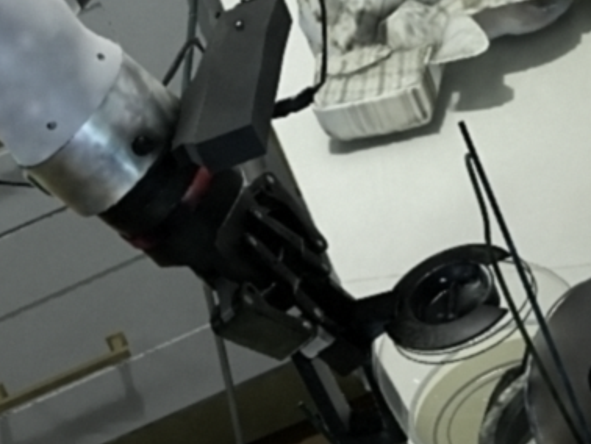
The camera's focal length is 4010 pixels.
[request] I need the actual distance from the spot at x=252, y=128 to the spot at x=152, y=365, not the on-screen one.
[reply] about 1.83 meters
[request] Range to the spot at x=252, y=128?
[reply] about 2.20 meters
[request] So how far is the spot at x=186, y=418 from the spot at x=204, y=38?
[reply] about 0.50 meters
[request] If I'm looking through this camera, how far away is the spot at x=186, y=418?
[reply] about 4.17 meters
